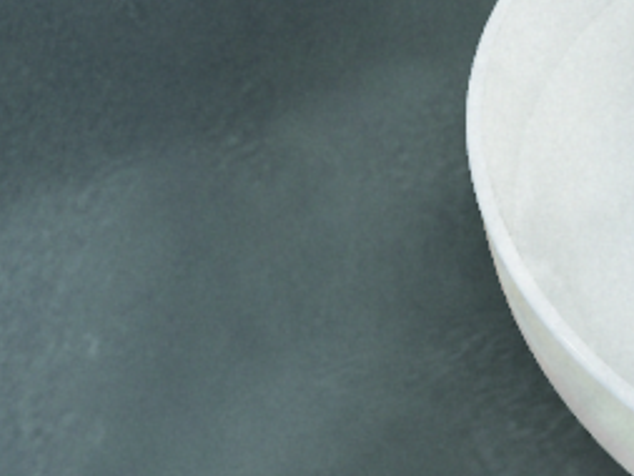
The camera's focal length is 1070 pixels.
[request] Between the spot at pixel (1, 111) and the spot at pixel (447, 324), what's closest to the camera? Format: JSON
[reply] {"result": "spot at pixel (447, 324)"}
[request] For this photo, is the spot at pixel (329, 291) or the spot at pixel (116, 8) closer to the camera? Format: JSON
[reply] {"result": "spot at pixel (329, 291)"}
[request] What's the camera's distance to the spot at pixel (33, 53) in inches? Format: JSON
[reply] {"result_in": 9.0}
